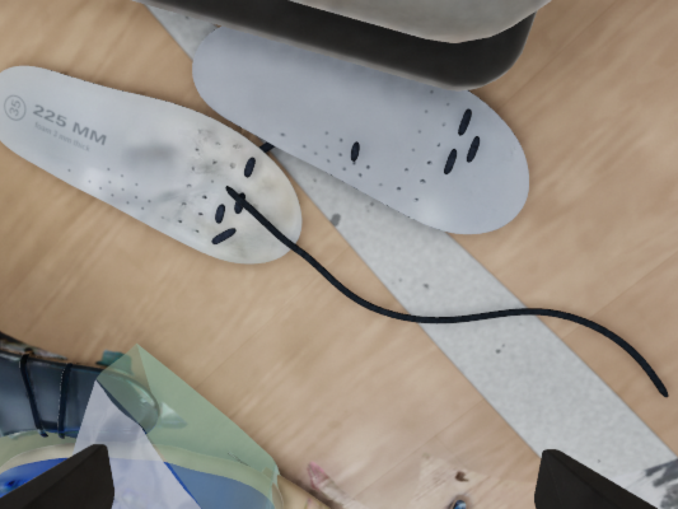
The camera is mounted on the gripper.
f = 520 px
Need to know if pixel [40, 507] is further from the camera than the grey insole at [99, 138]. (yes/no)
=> no
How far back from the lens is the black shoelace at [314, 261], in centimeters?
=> 35.0cm
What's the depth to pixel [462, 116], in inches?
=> 12.5in
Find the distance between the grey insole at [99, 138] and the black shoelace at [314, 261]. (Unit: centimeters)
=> 16.1cm
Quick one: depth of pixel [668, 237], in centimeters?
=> 33.8cm
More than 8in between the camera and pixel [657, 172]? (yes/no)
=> yes
